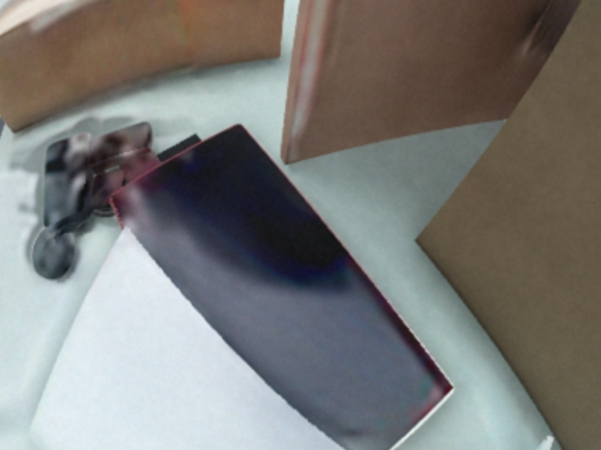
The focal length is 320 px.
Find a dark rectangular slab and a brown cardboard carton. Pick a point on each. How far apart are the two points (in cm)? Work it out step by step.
Dark rectangular slab: at (292, 271), depth ≈ 12.3 cm
Brown cardboard carton: at (72, 10), depth ≈ 9.6 cm
Difference across the image ≈ 17.7 cm
Depth difference = 12.3 - 9.6 = 2.7 cm
Straight-line distance = √(difference across the image² + depth difference²) = √(17.7² + 2.7²) = 17.9 cm
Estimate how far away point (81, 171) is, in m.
0.125
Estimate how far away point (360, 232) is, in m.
0.144
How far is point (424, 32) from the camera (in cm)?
9.9
